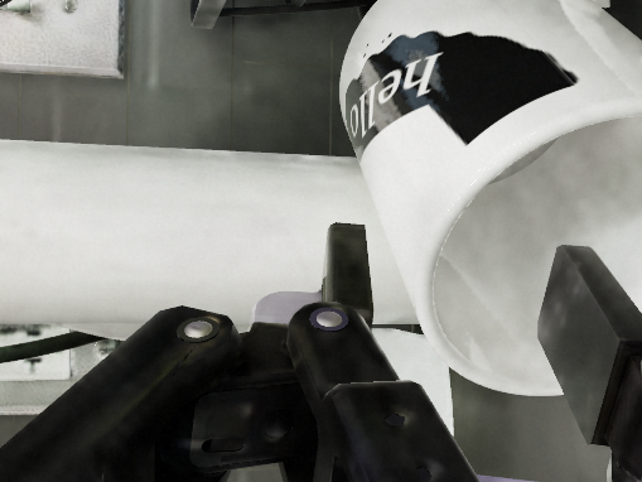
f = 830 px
sensor-to-black cable at pixel column 4, row 353 distance (cm) ... 33.4
sensor-to-spot at column 3, row 290 distance (cm) ... 27.5
true distance the black cable at pixel column 4, row 353 to the spot at column 3, row 290 (cm) ... 7.0
depth excess of the spot at column 61, row 10 over the spot at column 434, row 446 (cm) ... 31.0
closest between the spot at column 362, row 452 and the spot at column 563, row 415 ... spot at column 362, row 452
